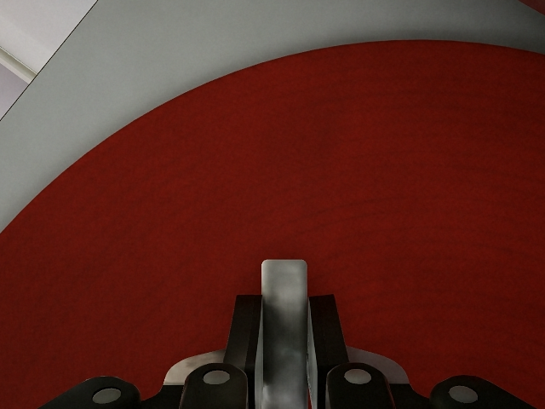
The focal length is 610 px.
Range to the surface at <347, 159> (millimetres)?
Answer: That's 207 millimetres.
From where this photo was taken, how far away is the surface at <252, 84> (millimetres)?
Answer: 211 millimetres, roughly.
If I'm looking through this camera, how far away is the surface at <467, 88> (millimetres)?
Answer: Roughly 211 millimetres from the viewpoint.
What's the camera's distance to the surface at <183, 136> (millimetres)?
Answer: I'd say 208 millimetres.
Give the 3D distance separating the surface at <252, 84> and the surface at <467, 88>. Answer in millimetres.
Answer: Roughly 75 millimetres in a straight line.
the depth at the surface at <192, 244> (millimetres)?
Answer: Roughly 203 millimetres from the viewpoint.
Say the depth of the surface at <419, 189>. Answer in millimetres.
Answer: The surface at <419, 189> sits about 206 millimetres away.
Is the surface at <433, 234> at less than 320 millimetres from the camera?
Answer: yes
